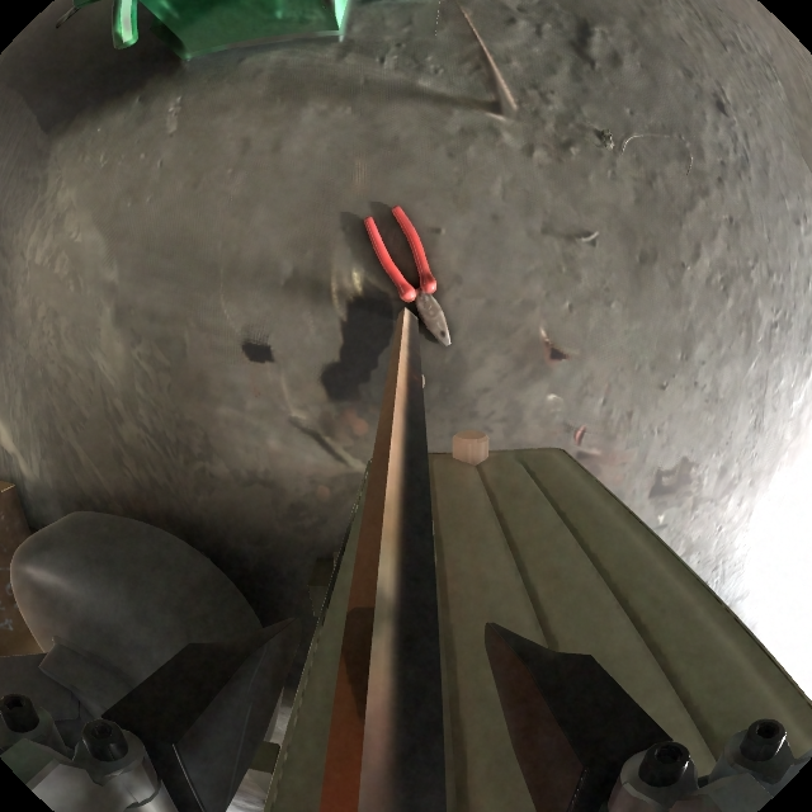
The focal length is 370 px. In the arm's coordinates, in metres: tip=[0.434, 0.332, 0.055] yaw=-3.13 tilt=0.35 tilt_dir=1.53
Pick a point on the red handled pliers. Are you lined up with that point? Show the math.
Red handled pliers: at (435, 321)
Going straight down, the gripper lands at: (400, 518)
Gap right in the picture ≈ 0.035 m
Gap up in the picture ≈ 0.080 m
Picture right, in the arm's axes = (cos(yaw), sin(yaw)) = (cos(-3.13), sin(-3.13)) = (-1.000, -0.012)
Picture up, in the arm's axes = (-sin(yaw), cos(yaw)) = (0.012, -1.000)
Move = gap right × picture right + gap up × picture up = 0.035 × (-1.000, -0.012) + 0.080 × (0.012, -1.000) = (-0.034, -0.080) m
New position = tip + move = (0.434, 0.332) + (-0.034, -0.080) = (0.400, 0.252) m
Length of the move = √((-0.034)² + (-0.080)²) = 0.087 m
Lined up (within 0.02 m)? 0.087 ≥ 0.02, so no
